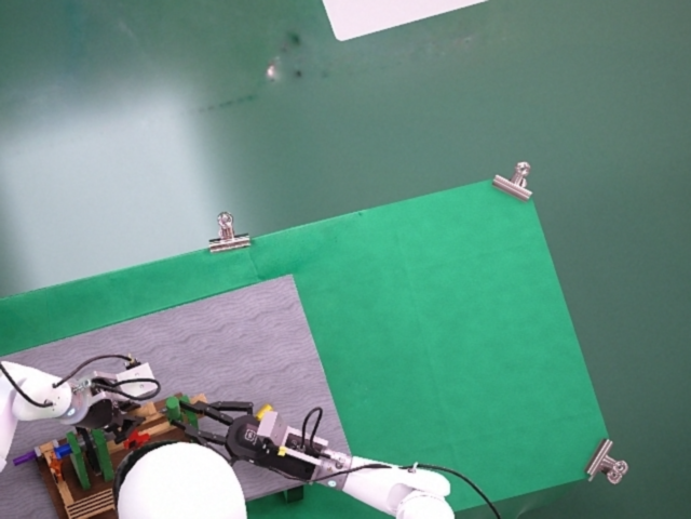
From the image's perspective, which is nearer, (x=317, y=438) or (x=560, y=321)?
(x=317, y=438)

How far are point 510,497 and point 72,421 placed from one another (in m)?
0.930

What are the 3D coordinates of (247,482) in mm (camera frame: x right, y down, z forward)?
(-166, 379, 4578)

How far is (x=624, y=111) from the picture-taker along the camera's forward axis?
5.795m

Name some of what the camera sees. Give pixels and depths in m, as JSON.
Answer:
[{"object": "green post", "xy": [172, 402], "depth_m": 4.445}, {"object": "silver binder clip", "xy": [225, 230], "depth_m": 4.933}]

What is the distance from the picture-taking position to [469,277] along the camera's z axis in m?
4.915

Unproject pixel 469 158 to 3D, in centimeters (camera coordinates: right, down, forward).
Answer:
(26.4, -21.6, 574.6)

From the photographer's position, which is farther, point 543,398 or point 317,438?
point 543,398

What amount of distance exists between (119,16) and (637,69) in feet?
3.717

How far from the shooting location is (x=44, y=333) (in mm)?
4857

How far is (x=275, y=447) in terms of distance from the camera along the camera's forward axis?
438.4cm

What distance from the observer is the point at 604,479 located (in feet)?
17.962

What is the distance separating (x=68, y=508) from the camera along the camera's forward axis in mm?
4480

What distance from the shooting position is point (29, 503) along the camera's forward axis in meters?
4.557

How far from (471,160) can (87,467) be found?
1481mm

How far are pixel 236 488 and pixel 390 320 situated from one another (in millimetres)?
1101

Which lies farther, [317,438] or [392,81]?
[392,81]

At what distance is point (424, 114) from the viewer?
18.977 feet
